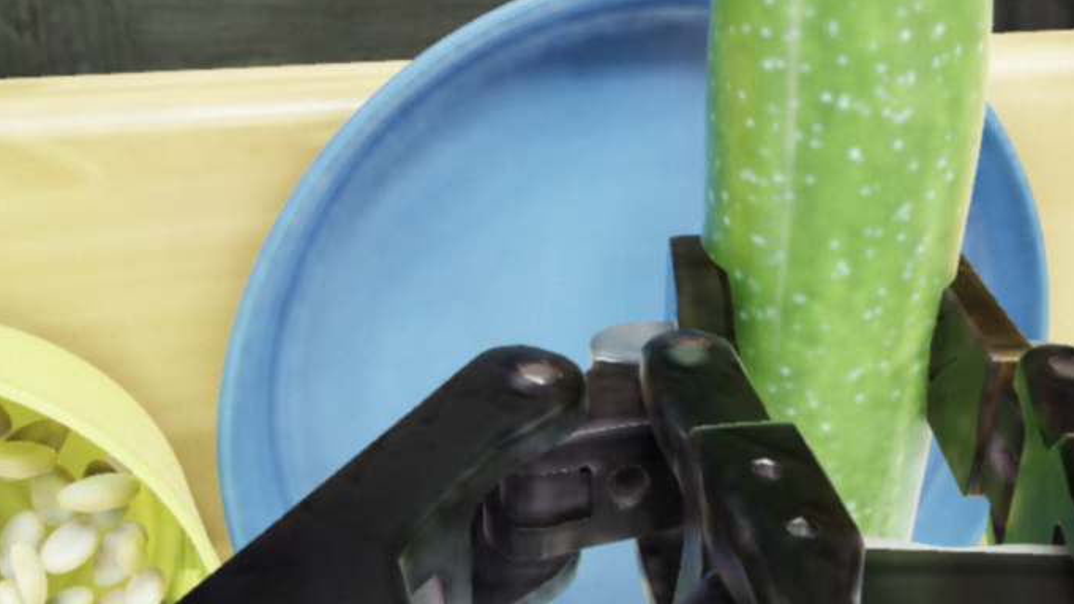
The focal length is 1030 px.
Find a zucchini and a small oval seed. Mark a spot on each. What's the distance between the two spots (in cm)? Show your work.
Zucchini: at (839, 196), depth ~ 13.9 cm
Small oval seed: at (21, 558), depth ~ 18.9 cm
Gap in the image plane ~ 15.7 cm
Depth gap = 18.9 - 13.9 = 5.0 cm
Distance = sqrt(gap in the image plane**2 + depth gap**2) = sqrt(15.7**2 + 5.0**2) = 16.5 cm
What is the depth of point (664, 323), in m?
0.144
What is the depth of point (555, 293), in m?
0.226
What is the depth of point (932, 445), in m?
0.269
